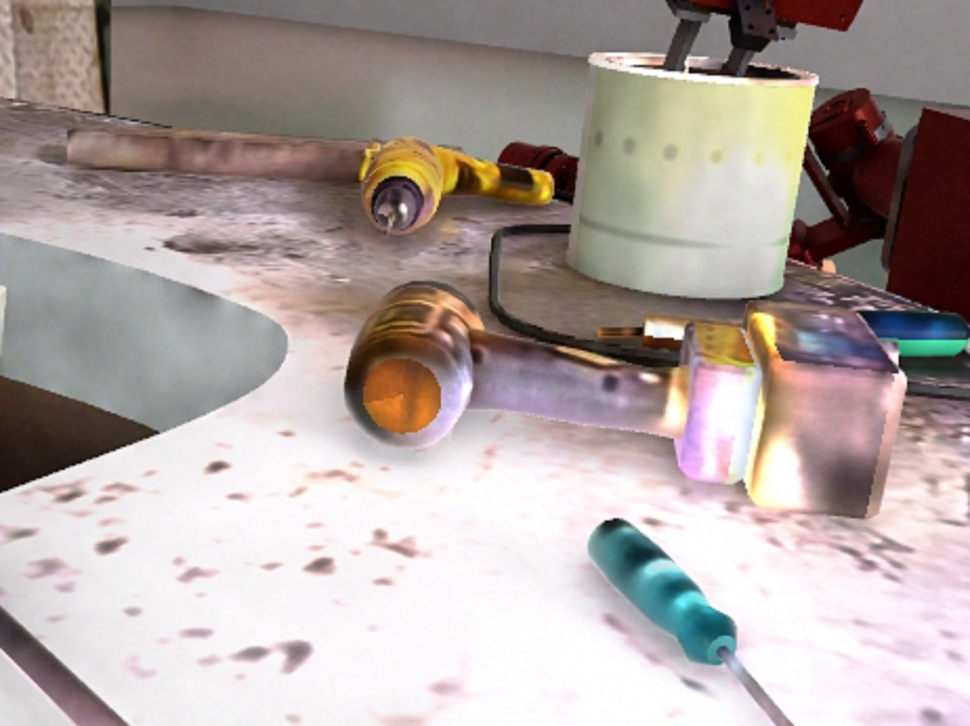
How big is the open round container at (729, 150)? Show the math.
Actual size ≈ 15.5 cm
Opposite edges: (577, 164), (797, 188)
Size in the image = √((797 − 577)² + (188 − 164)²) = 221 px
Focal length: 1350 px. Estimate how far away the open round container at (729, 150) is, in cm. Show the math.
Depth = focal length × actual size / size in the image = 1350 × 15.5 / 221 = 94.7 cm
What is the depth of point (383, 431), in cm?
61.2
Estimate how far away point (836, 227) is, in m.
1.469
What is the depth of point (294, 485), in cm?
58.2
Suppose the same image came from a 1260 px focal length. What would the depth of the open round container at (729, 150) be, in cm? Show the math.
Depth = focal length × actual size / size in the image = 1260 × 15.5 / 221 = 88.4 cm
